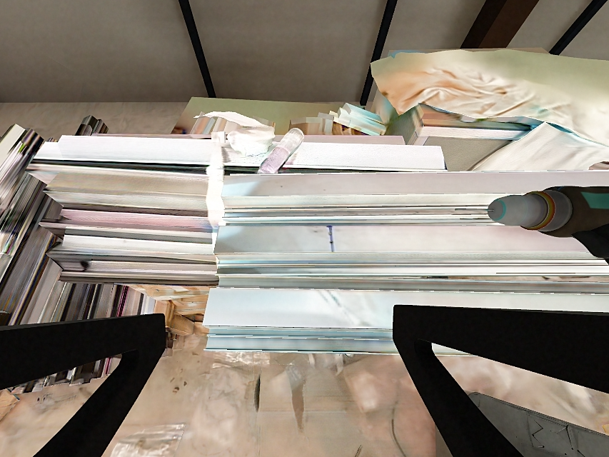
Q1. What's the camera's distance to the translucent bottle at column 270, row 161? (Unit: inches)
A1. Around 17.3 in.

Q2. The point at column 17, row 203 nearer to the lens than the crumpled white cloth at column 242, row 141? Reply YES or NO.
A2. NO

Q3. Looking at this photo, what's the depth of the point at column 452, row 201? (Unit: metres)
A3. I'd say 0.329 m.

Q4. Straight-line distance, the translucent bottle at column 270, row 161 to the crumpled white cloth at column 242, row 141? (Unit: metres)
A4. I'd say 0.096 m.

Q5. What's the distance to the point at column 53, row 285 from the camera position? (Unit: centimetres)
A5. Looks like 66.8 cm.

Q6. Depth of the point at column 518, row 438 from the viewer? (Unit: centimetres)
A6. 73.3 cm or so.

